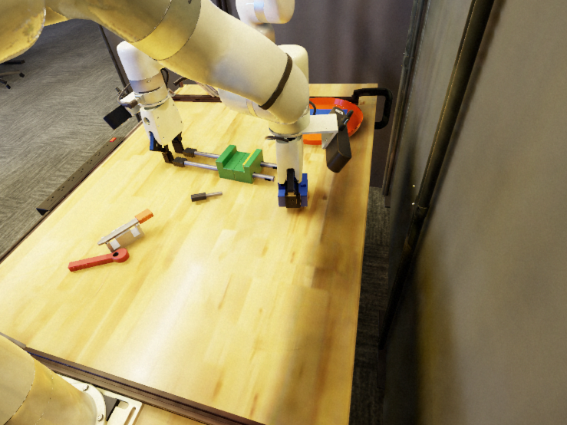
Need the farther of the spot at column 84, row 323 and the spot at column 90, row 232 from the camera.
the spot at column 90, row 232
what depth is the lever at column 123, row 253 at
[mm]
roughly 660 millimetres
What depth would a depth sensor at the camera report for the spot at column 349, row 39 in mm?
roughly 1423 millimetres
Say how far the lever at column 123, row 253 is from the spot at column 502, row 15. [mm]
roughly 744 millimetres
